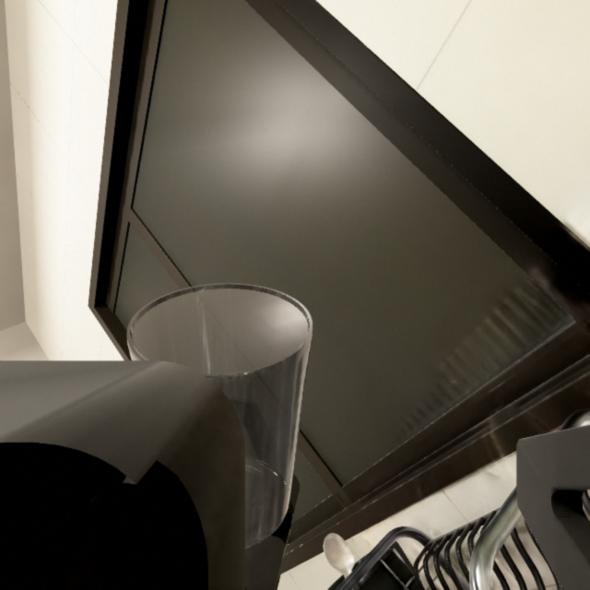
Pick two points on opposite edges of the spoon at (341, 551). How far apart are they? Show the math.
Real size ≈ 4.3 cm
Edges: (329, 564), (348, 544)
Size in the image = √((348 - 329)² + (564 - 544)²) = 28 px
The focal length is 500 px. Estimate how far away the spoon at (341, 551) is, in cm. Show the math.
Depth = focal length × real size / size in the image = 500 × 4.3 / 28 = 76.8 cm
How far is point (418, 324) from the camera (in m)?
0.718
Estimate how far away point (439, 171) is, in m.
0.605
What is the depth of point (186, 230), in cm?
108.6
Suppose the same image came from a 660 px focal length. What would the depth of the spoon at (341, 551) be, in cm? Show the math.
Depth = focal length × real size / size in the image = 660 × 4.3 / 28 = 101.4 cm
